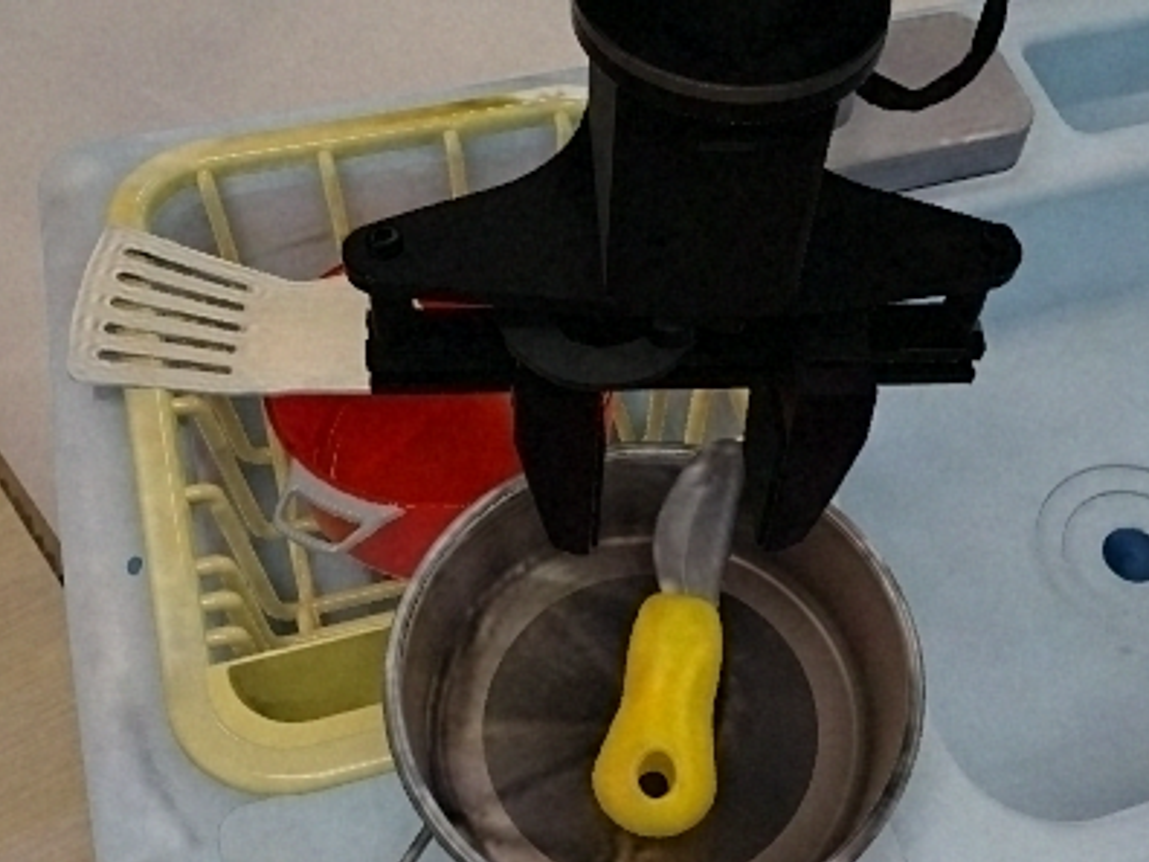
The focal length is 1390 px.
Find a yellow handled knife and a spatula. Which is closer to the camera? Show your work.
Yellow handled knife: at (657, 741), depth ≈ 25.6 cm
Spatula: at (314, 317), depth ≈ 33.1 cm
Comparison: 25.6 < 33.1
Closer: yellow handled knife
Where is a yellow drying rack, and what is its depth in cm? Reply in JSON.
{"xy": [291, 712], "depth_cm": 30.7}
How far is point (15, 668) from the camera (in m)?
0.376
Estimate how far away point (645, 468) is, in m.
0.284
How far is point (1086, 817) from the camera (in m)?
0.350
